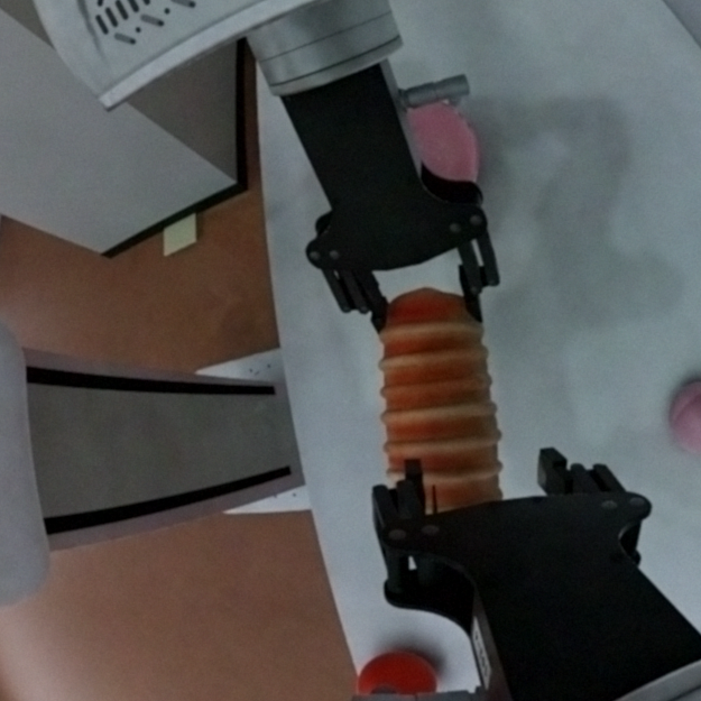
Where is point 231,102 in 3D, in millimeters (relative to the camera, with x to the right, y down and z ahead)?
(-499, -953, 1443)

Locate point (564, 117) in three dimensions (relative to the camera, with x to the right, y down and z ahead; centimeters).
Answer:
(22.7, -24.3, 36.3)

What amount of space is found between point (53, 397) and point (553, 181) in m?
0.597

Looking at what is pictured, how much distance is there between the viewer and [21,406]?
241mm

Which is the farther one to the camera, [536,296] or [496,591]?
[536,296]

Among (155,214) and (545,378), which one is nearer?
(545,378)

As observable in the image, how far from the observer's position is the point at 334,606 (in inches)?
47.41

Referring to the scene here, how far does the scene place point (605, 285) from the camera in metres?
0.343

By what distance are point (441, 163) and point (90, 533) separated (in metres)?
0.577

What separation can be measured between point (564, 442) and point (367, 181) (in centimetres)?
30.4

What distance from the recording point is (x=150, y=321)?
1596 mm

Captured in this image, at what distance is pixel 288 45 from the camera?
0.379 feet

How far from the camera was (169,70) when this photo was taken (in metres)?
0.065

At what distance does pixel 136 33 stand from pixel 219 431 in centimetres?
67.9

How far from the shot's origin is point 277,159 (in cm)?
50.1

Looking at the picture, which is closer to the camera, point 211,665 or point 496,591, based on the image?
point 496,591

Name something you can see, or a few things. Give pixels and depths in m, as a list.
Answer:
- pink toy peach [692, 420]: 0.270 m

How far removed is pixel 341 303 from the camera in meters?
0.235
